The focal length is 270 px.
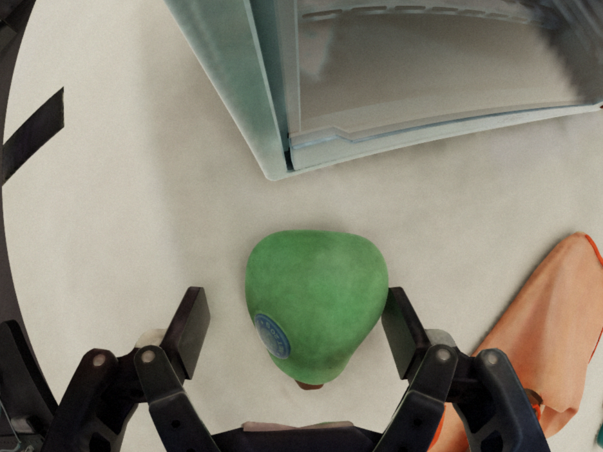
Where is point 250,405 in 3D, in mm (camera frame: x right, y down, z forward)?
(-32, 117, 149)

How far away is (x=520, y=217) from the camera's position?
0.158 m

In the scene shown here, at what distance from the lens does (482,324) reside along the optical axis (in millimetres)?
154

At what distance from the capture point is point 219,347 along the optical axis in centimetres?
15.1

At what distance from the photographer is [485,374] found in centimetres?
6.6

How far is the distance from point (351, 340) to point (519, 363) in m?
0.152

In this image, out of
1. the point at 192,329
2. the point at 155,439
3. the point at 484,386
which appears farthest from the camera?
the point at 155,439

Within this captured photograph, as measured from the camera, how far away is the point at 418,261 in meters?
0.156

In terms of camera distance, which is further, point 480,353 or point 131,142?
point 131,142

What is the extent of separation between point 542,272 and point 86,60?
1.365ft

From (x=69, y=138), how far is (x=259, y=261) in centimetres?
19.7

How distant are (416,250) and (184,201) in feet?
0.473

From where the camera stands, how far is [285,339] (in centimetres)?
9.5

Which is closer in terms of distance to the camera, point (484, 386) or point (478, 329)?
point (484, 386)

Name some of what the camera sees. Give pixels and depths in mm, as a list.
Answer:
- green plush toy (324, 274): 96 mm

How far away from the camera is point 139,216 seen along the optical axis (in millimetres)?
155

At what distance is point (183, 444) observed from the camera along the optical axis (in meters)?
0.045

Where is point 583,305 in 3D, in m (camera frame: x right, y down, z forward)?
(0.257, 0.073, 0.147)
